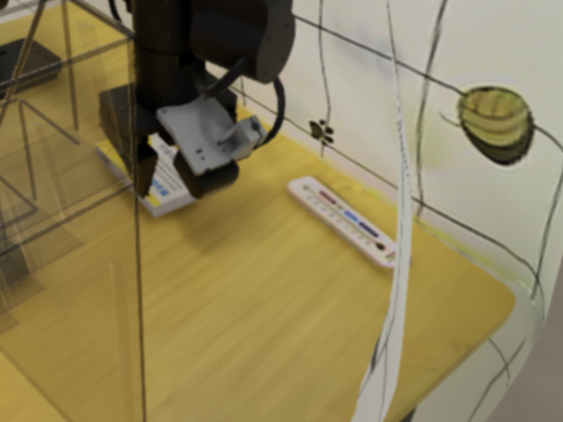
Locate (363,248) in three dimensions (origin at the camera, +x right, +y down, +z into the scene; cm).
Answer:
(7.3, 3.3, 65.3)

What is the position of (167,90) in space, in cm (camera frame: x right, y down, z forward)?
(-9.1, -9.7, 58.6)

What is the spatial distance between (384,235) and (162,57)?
0.835 ft

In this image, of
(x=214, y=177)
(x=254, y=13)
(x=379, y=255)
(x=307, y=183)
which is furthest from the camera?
(x=307, y=183)

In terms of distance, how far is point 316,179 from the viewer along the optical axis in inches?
28.27

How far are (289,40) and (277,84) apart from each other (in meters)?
0.10

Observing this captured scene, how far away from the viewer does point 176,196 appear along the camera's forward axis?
668mm

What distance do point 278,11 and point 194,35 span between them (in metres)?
0.07

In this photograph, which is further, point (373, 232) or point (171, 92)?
point (373, 232)

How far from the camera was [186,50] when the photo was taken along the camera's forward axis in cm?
56.9

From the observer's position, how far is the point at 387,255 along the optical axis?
649 millimetres

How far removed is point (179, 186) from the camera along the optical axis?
26.71 inches

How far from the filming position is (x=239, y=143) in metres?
0.58

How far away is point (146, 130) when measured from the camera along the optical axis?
1.920 ft

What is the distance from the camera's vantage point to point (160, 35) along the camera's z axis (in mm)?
555

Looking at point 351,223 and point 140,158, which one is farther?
point 351,223

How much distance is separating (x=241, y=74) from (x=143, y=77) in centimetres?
10.3

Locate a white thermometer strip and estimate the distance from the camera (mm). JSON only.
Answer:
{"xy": [370, 247], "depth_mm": 655}
